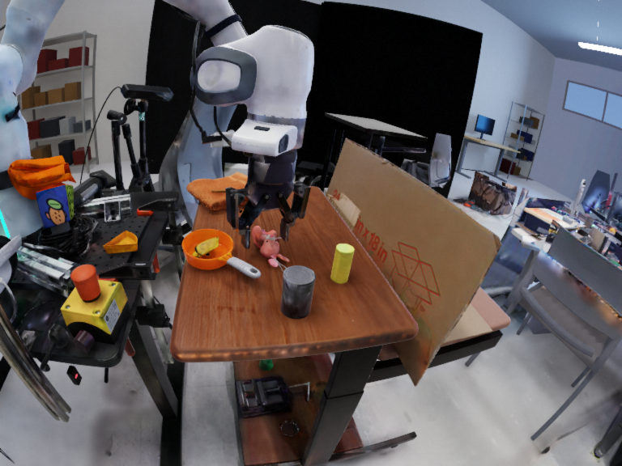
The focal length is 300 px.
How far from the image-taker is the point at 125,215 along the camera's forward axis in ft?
2.04

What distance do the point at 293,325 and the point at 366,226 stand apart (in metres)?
0.34

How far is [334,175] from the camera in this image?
869 millimetres

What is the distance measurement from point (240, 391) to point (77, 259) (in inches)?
28.38

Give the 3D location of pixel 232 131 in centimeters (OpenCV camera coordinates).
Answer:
(-13.0, -16.9, 46.6)

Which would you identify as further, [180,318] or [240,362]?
[240,362]

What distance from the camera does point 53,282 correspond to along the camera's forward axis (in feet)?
1.18

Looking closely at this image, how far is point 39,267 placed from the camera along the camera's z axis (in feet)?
1.14

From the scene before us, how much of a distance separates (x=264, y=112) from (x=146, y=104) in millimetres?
581

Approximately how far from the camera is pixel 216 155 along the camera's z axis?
1.29m

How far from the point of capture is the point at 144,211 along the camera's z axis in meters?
0.63

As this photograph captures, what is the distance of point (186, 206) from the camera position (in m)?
1.18

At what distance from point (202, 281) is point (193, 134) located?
825 millimetres

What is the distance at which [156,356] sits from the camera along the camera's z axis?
718mm

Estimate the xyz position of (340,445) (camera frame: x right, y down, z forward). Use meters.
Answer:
(0.098, 0.703, 0.809)

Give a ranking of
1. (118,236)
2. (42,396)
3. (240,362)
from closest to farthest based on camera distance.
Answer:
1. (42,396)
2. (118,236)
3. (240,362)

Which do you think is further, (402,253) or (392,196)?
(392,196)
